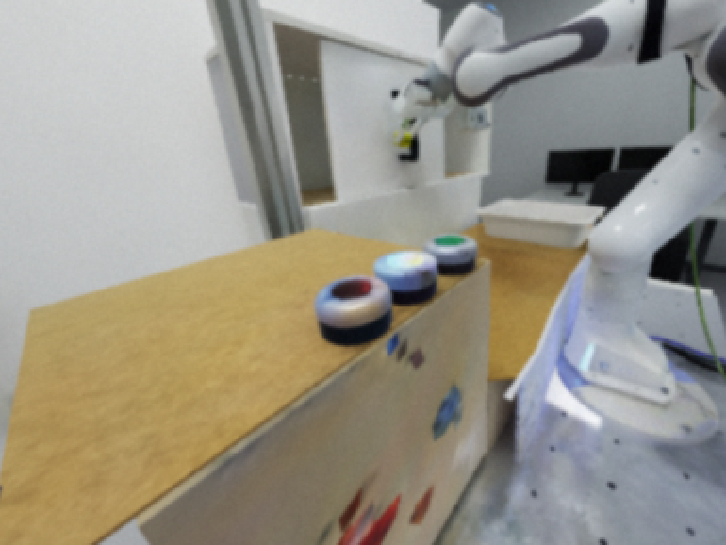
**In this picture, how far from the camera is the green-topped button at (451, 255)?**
12.9 inches

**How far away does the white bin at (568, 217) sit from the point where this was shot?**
40.2 inches

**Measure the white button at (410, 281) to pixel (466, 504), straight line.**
17.7 inches

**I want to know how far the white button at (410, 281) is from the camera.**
11.2 inches

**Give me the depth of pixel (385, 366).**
10.6 inches

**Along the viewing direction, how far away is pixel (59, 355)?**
12.9 inches

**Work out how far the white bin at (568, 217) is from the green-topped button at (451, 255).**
40.7 inches

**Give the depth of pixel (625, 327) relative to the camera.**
21.9 inches

